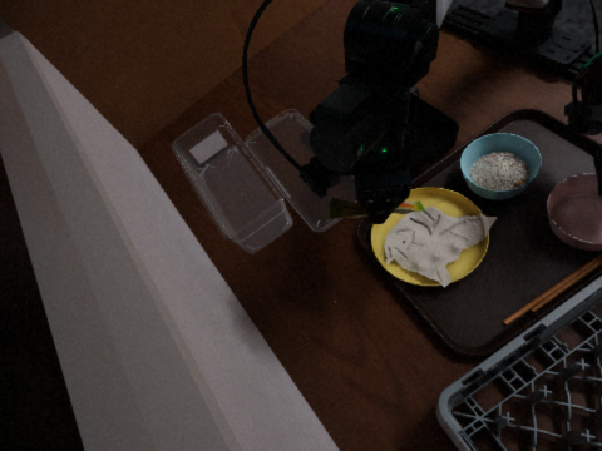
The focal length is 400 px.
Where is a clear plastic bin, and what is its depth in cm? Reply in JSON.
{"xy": [215, 152], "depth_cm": 94.1}
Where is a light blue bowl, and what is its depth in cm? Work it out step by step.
Location: (519, 150)
Edge pixels: (472, 190), (525, 138)
Span in pixels = √((525 - 472)² + (190 - 138)²) = 74 px
Actual span ≈ 12.1 cm
Depth = focal length × actual span / span in pixels = 400 × 12.1 / 74 = 65.4 cm
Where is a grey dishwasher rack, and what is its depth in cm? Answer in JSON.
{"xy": [524, 340], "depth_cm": 47.9}
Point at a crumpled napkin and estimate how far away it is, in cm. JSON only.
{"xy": [438, 239], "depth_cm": 66.0}
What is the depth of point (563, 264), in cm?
59.3
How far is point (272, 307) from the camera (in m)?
0.717
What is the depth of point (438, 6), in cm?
38.2
